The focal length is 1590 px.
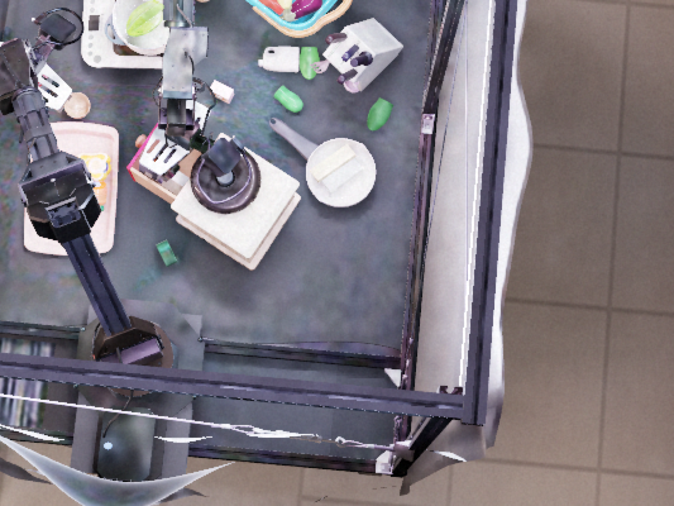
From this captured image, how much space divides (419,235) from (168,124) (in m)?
0.475

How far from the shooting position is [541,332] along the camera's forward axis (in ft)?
11.152

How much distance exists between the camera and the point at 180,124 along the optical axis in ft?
8.005

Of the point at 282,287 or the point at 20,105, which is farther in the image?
the point at 282,287

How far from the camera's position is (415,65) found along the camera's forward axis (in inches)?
106.72

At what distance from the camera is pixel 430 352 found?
2.221 meters

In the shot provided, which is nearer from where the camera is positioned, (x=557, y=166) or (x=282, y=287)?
(x=282, y=287)

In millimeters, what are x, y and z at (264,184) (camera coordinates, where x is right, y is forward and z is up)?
(-116, 2561, 111)

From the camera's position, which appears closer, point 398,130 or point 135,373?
point 135,373

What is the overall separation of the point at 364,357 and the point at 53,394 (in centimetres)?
51.3

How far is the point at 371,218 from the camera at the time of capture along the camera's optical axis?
2.663m

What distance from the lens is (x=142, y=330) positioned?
241.2cm

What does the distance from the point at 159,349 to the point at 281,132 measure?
17.34 inches

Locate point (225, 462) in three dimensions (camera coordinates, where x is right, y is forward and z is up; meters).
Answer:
(-0.234, 3.344, -0.440)

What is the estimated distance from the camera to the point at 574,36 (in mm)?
3515

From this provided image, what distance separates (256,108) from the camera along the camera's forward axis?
269.4cm

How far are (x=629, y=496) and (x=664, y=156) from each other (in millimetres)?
744

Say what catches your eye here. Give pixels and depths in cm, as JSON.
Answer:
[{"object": "white plastic container", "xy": [281, 55], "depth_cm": 268.4}, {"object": "teal basket", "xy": [299, 29], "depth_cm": 259.2}, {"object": "cream box", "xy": [252, 235], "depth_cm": 254.6}, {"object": "pale yellow block", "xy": [337, 157], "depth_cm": 265.4}, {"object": "green vegetable", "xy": [139, 27], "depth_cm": 264.6}]
